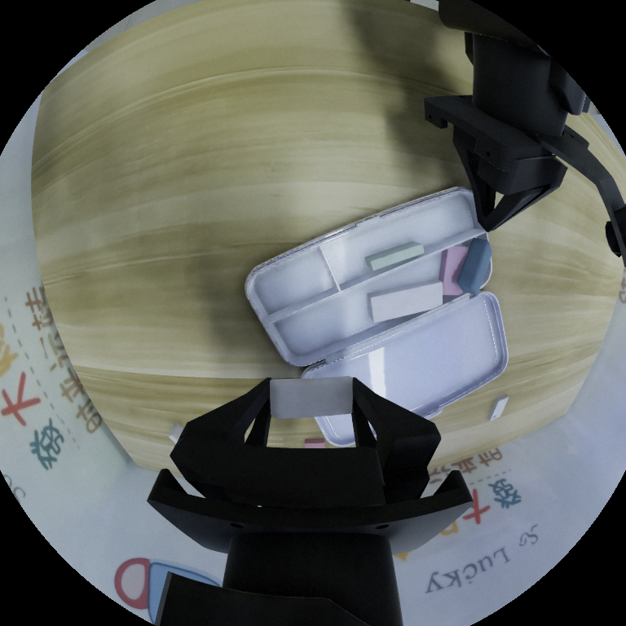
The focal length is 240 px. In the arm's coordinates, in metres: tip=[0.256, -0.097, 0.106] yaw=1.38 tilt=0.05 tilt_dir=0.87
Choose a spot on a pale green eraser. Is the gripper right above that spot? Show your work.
Pale green eraser: at (382, 262)
Going straight down, the gripper lands at: (308, 342)
Error right in the image: about 0.051 m
Error up in the image: about 0.071 m
Image right, in the arm's axes = (cos(yaw), sin(yaw)) = (cos(1.38), sin(1.38)) = (0.190, 0.982)
Image up, in the arm's axes = (-sin(yaw), cos(yaw)) = (-0.982, 0.190)
Move = error right * image right + error up * image up = 0.051 * (0.190, 0.982) + 0.071 * (-0.982, 0.190) = (-0.060, 0.064) m
New position = tip + move = (0.256, -0.097) + (-0.060, 0.064) = (0.196, -0.033) m
Length of the move = sqrt((-0.060)^2 + 0.064^2) = 0.088 m
Lined up (within 0.02 m)? 0.088 >= 0.02, so no
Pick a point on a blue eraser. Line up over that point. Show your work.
Blue eraser: at (476, 258)
Going straight down, the gripper lands at: (308, 342)
Error right in the image: about 0.131 m
Error up in the image: about 0.080 m
Image right, in the arm's axes = (cos(yaw), sin(yaw)) = (cos(1.38), sin(1.38)) = (0.190, 0.982)
Image up, in the arm's axes = (-sin(yaw), cos(yaw)) = (-0.982, 0.190)
Move = error right * image right + error up * image up = 0.131 * (0.190, 0.982) + 0.080 * (-0.982, 0.190) = (-0.054, 0.144) m
New position = tip + move = (0.256, -0.097) + (-0.054, 0.144) = (0.202, 0.047) m
Length of the move = sqrt((-0.054)^2 + 0.144^2) = 0.154 m
Lined up already (within 0.02 m)? 0.154 >= 0.02, so no
